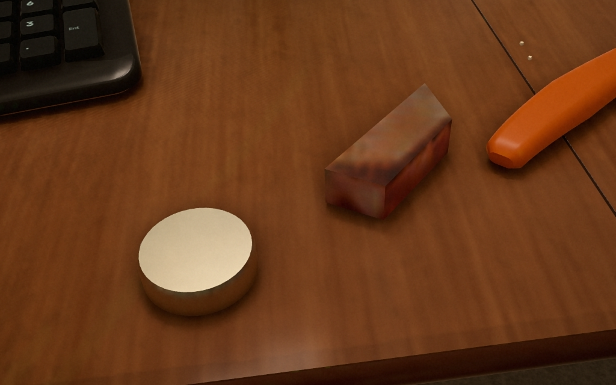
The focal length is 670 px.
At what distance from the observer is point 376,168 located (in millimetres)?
230

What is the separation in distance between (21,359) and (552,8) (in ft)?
0.946

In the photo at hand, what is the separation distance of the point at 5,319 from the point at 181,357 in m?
0.060

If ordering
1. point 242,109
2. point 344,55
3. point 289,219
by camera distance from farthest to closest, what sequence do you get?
point 344,55
point 242,109
point 289,219

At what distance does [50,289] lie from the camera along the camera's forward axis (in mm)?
219

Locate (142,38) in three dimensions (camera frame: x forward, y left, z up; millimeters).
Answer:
(334, 82, 77)

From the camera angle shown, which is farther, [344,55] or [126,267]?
[344,55]

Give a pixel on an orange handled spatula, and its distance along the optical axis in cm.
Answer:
[561,101], 25.9 cm

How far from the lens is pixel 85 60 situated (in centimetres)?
29.8

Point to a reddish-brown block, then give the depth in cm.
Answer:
(397, 171), 22.9 cm

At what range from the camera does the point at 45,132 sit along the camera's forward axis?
0.921 ft

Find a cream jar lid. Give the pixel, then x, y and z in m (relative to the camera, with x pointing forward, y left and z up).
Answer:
(212, 255), at (0.211, 0.030, -0.020)

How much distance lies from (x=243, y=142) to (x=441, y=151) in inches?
3.08

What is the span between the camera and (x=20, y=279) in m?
0.222

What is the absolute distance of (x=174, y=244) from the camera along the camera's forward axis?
0.707ft

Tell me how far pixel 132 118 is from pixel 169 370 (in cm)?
12.8

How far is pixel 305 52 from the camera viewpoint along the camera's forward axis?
0.318m

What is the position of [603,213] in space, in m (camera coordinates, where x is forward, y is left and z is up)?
(0.233, -0.102, -0.007)

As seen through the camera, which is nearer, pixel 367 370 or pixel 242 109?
pixel 367 370

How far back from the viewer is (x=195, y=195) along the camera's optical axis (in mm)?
249
